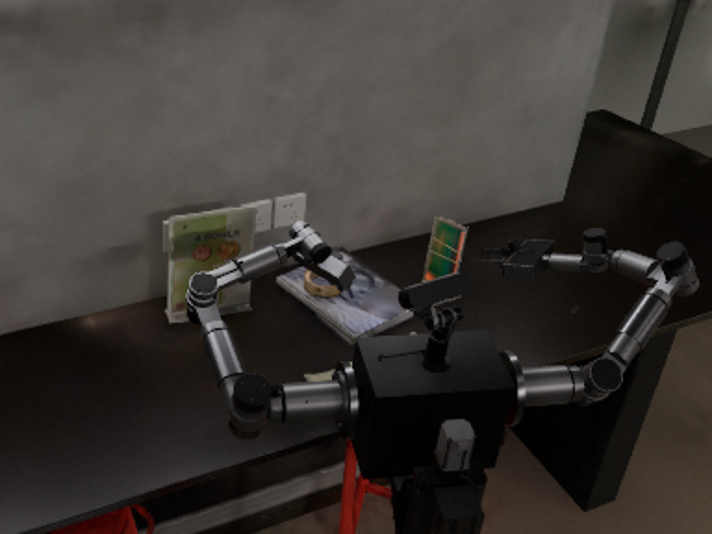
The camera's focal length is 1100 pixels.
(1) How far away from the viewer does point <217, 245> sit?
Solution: 2.67 m.
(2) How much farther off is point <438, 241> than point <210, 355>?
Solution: 0.60 m.
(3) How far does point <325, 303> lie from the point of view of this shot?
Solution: 2.80 m.
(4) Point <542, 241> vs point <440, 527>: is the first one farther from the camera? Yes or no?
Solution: Yes.
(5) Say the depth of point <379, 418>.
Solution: 2.14 m.
